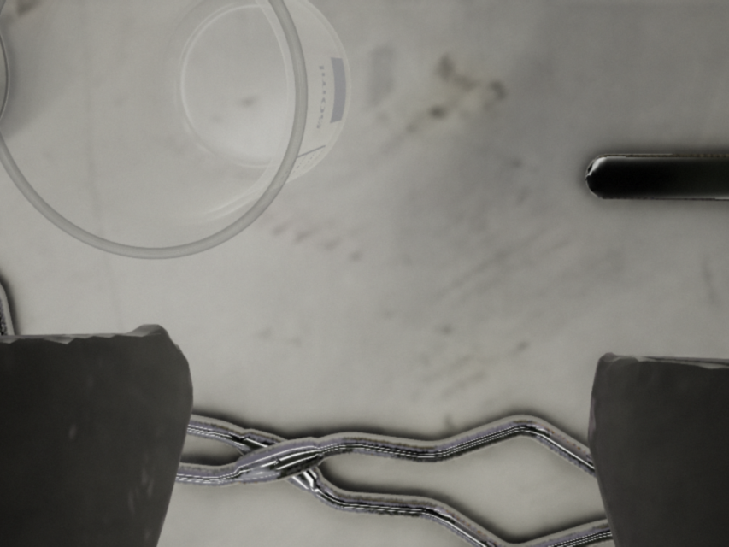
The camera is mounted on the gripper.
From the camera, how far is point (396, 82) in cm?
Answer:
Roughly 17.2 cm
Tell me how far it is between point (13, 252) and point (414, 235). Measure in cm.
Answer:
Roughly 9.5 cm
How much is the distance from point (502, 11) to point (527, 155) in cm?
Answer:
Roughly 2.9 cm
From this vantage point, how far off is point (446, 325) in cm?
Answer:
Roughly 18.2 cm
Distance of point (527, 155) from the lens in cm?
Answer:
Roughly 17.1 cm
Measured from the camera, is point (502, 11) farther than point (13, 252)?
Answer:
No
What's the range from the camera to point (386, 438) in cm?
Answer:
Roughly 18.6 cm
